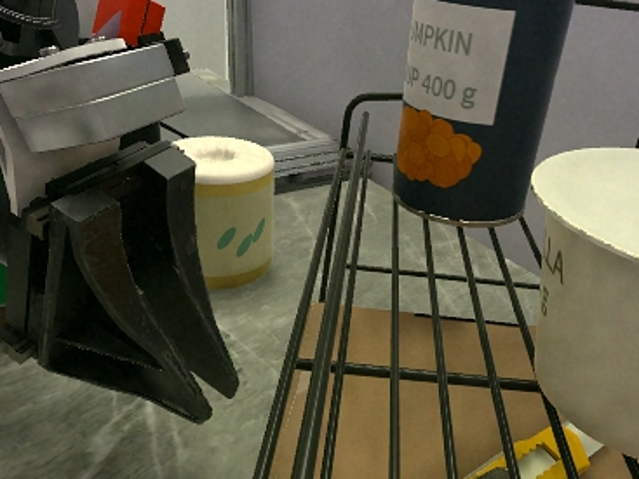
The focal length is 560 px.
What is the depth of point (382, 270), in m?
0.409
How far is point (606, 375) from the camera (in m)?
0.146
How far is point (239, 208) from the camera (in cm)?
42.4
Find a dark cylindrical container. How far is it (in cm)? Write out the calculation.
Location: (493, 141)
Edge pixels: (404, 95), (546, 111)
Apparent size = sqrt((546 - 404)**2 + (111 - 95)**2) = 143 px
Actual size ~ 6.8 cm
Depth = focal length * actual size / apparent size = 560 * 6.8 / 143 = 26.6 cm
